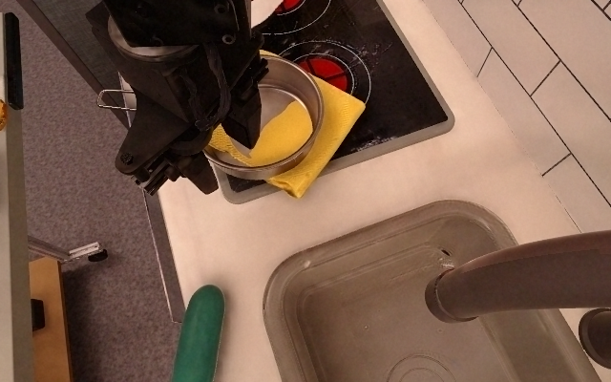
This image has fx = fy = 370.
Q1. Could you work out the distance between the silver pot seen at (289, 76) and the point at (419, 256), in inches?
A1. Looks like 7.3 inches.

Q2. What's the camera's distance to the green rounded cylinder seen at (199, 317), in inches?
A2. 8.8 inches.

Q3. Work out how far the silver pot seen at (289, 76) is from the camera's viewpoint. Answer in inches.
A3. The silver pot seen at (289, 76) sits about 11.4 inches away.

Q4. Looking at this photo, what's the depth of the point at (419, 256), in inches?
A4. It's about 12.7 inches away.

